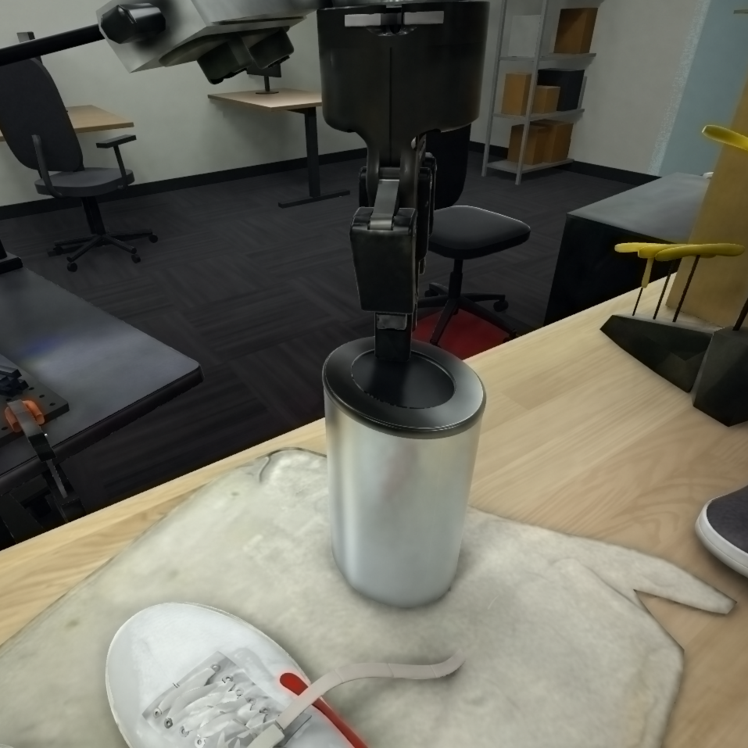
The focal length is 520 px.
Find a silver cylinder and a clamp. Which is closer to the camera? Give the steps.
Silver cylinder: at (374, 517), depth ≈ 29.9 cm
Clamp: at (16, 413), depth ≈ 50.1 cm
Compare the depths: 29.9 < 50.1
Answer: silver cylinder
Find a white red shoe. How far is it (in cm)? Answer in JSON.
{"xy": [321, 687], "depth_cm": 24.4}
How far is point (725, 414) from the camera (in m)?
0.495
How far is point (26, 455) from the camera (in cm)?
51.6
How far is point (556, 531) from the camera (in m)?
0.395
